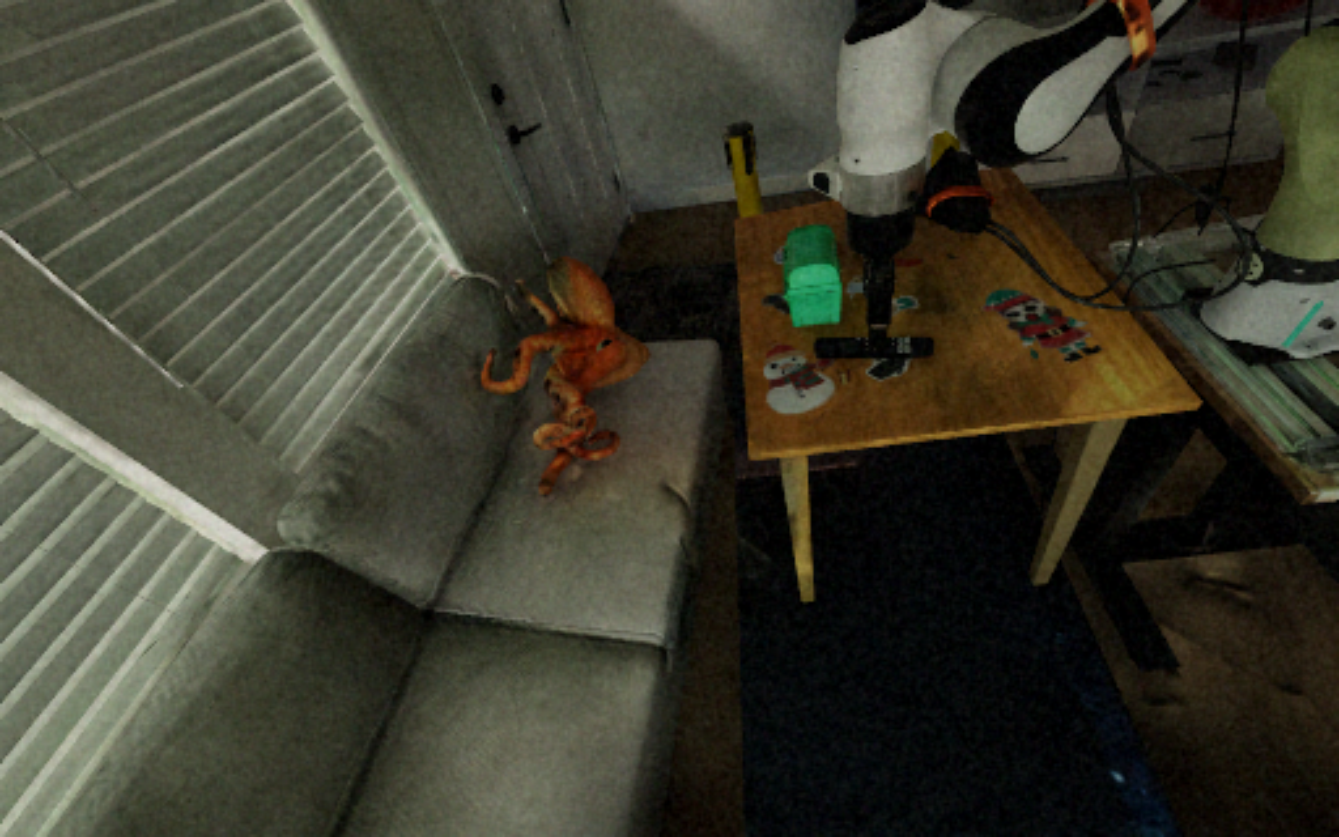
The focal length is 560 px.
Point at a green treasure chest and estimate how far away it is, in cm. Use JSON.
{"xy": [819, 257], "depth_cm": 80.4}
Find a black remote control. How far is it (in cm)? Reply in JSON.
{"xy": [924, 346], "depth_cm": 75.7}
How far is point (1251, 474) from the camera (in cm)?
82.7
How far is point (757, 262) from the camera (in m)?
1.01
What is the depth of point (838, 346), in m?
0.79
